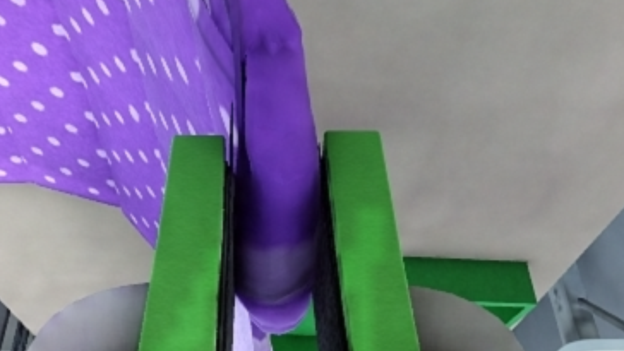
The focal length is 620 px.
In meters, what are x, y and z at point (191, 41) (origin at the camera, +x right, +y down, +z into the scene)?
(-0.031, -0.034, 0.154)

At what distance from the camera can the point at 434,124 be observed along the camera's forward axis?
1.415 feet

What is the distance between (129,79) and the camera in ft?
0.925

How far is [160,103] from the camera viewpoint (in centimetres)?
25.0

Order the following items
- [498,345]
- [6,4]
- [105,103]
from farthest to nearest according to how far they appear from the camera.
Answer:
[105,103], [6,4], [498,345]

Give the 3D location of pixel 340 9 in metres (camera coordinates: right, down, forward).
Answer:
(0.015, -0.092, 0.339)

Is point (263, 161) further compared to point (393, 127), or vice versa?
point (393, 127)

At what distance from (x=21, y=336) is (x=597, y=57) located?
66.53 inches

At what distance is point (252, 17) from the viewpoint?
79 mm

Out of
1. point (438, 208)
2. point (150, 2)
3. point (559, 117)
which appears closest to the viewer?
point (150, 2)

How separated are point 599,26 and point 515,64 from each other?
48 mm

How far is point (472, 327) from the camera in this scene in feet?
0.228

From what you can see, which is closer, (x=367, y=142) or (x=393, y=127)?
(x=367, y=142)

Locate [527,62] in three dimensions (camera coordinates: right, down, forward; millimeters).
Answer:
(129, -69, 383)

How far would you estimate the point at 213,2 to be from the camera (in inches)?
4.34

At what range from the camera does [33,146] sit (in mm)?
419

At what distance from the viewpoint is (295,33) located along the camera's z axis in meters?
0.081

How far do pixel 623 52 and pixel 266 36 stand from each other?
1.175ft

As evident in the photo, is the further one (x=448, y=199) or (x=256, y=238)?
(x=448, y=199)

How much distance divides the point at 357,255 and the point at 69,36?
0.284 metres

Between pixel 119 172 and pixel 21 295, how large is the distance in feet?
1.165

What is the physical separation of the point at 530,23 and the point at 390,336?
33.0 centimetres

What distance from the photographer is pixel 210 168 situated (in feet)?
0.265
